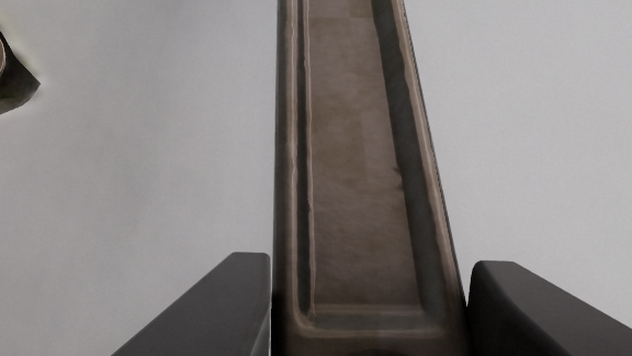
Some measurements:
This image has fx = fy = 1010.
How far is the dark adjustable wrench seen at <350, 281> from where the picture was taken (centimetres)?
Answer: 11.0 centimetres, roughly.
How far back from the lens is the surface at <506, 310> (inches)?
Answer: Around 3.6 inches.
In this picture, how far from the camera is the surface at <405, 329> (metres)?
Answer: Roughly 0.104 metres from the viewpoint.
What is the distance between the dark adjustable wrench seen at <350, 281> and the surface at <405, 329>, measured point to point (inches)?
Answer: About 0.4 inches apart.
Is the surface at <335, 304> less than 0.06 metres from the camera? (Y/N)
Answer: N
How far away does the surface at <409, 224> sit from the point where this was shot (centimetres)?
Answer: It's 11.6 centimetres away.
